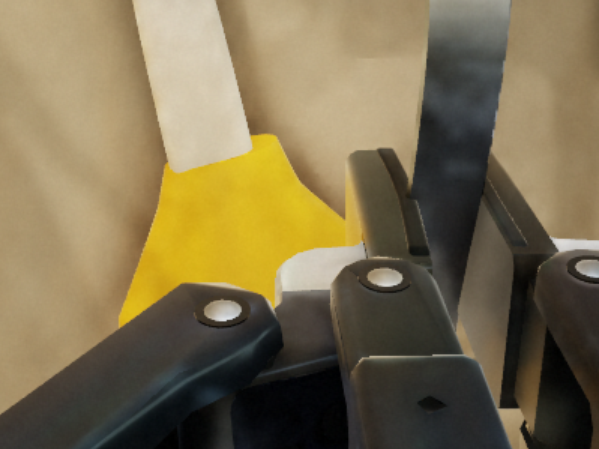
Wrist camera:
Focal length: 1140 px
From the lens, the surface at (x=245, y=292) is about 12.4 cm away.
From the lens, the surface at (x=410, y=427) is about 9.5 cm away.
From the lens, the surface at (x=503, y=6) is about 13.5 cm away.
